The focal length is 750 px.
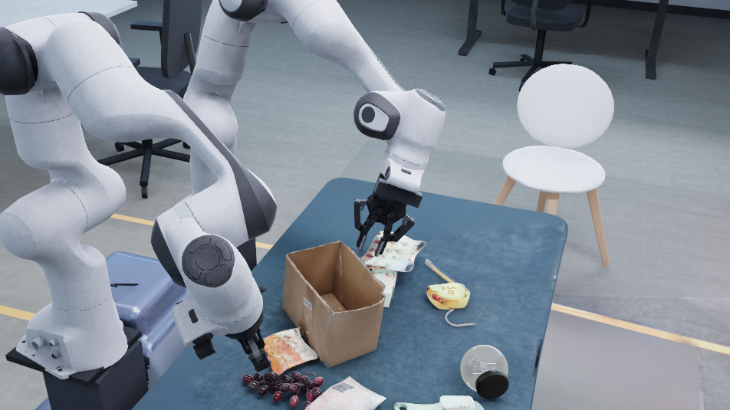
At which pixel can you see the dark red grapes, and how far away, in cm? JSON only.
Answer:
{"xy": [285, 382], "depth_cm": 146.3}

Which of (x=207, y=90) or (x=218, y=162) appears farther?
(x=207, y=90)

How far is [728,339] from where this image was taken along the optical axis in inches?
112.05

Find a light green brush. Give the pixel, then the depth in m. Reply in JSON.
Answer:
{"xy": [475, 408], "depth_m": 1.439}

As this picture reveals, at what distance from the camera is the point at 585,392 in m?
2.570

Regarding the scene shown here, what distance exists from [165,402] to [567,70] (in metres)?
2.235

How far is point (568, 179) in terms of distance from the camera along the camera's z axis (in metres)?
2.952

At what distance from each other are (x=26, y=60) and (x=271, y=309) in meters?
0.802

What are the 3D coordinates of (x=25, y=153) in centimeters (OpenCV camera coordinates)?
(-57.9, -8.8, 128.9)

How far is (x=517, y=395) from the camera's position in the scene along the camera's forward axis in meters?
1.483

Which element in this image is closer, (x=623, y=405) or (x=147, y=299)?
(x=147, y=299)

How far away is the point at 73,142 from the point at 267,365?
1.691 feet

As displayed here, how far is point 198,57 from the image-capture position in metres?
1.723

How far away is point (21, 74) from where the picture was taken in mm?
1115

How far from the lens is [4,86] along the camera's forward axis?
1128 mm

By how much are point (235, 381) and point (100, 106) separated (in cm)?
66.4

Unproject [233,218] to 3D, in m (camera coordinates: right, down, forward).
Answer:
(-0.185, 0.018, 1.059)

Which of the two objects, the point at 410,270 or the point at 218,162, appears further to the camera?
the point at 410,270

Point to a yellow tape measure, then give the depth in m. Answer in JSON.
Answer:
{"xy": [454, 300], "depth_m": 1.705}

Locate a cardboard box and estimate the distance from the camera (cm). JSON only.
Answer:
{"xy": [332, 270], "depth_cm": 172.7}

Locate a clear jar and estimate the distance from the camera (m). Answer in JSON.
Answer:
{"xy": [487, 360], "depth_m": 1.456}

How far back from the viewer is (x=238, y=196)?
1.063 meters
